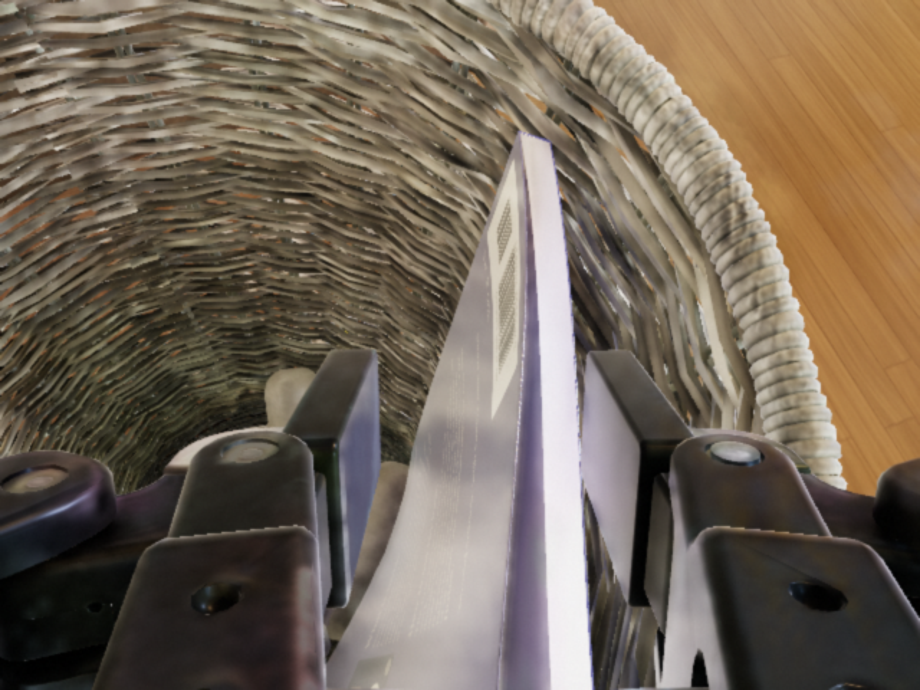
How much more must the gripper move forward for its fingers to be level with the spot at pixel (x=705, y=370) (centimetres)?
3.7 cm along the approach axis.
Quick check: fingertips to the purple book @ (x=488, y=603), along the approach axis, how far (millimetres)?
Roughly 9 mm.
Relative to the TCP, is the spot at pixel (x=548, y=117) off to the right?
Yes.
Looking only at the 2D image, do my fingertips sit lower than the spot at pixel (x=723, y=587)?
No.
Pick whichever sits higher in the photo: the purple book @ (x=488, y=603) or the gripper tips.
The gripper tips are higher in the photo.
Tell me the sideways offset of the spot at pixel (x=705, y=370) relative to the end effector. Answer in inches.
My estimate is 1.9 in to the right.
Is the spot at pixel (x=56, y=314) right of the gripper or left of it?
left
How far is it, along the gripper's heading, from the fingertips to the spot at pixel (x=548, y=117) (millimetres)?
The spot at pixel (x=548, y=117): 81 mm.
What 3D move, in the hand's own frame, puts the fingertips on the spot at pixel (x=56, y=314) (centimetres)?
The gripper should go 15.7 cm to the left, 2.5 cm down and 16.2 cm forward.
